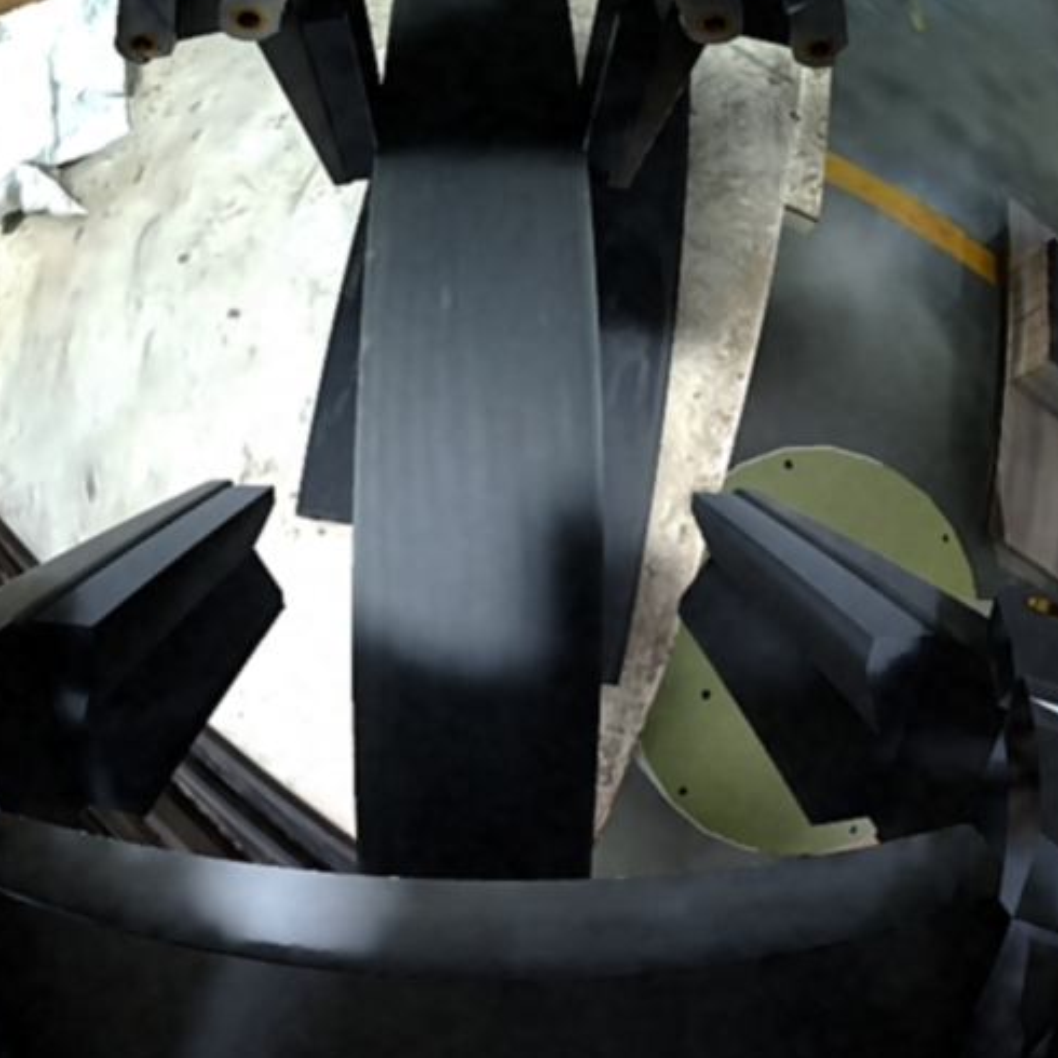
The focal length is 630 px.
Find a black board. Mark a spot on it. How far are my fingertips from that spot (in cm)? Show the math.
Where the fingertips would meet: pixel (482, 535), depth ≈ 10.9 cm
Black board: pixel (512, 597), depth ≈ 11.9 cm
Ahead = object depth - fingertip depth = 11.9 - 10.9 = 1.0 cm
Right of the fingertips ≈ 0.6 cm
Down from the fingertips ≈ 1.1 cm
Distance = sqrt(ahead^2 + right^2 + down^2) = sqrt(1.0^2 + 0.6^2 + 1.1^2) = 1.6 cm
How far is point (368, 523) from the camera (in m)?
0.12
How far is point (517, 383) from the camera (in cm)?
12.0
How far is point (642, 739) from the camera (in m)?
0.74
